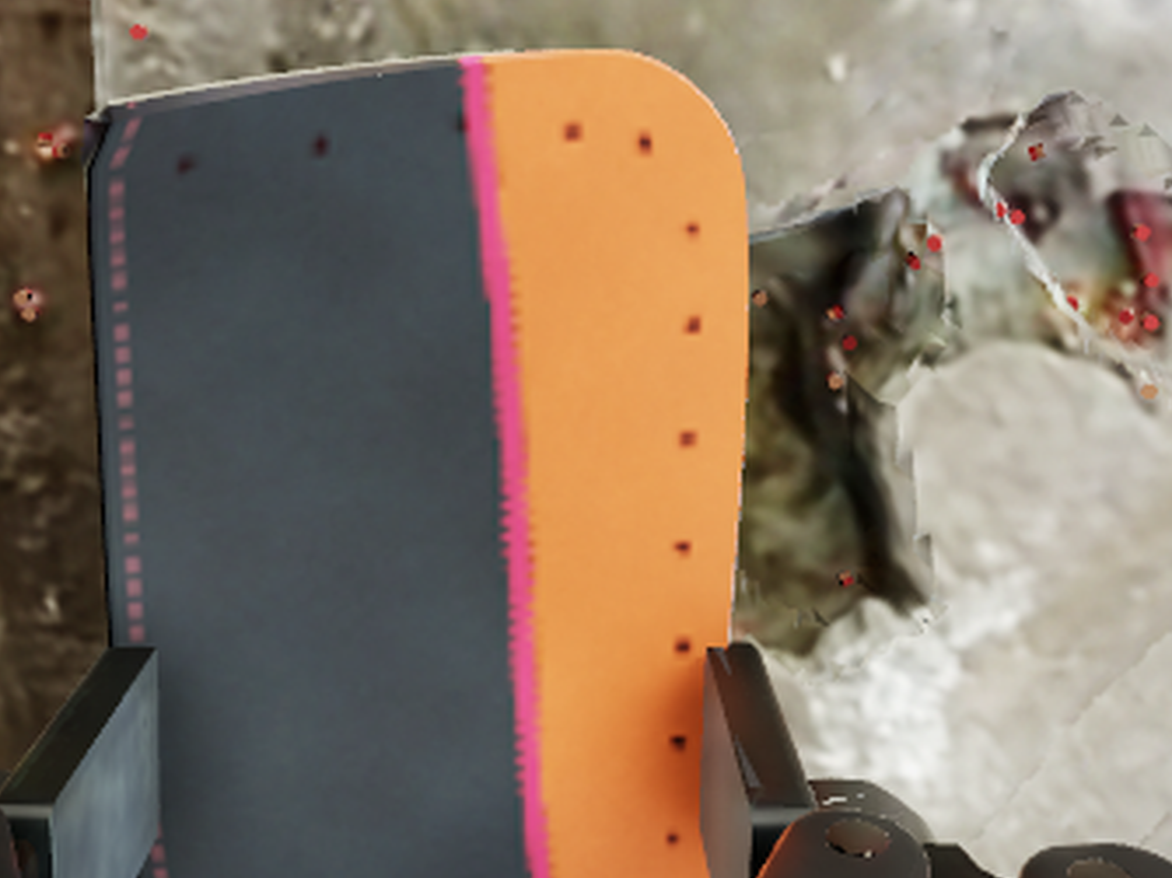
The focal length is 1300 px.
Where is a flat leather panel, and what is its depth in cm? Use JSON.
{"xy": [299, 302], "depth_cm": 14.0}
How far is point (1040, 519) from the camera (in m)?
0.168
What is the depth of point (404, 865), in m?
0.152
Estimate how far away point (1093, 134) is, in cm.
16.7
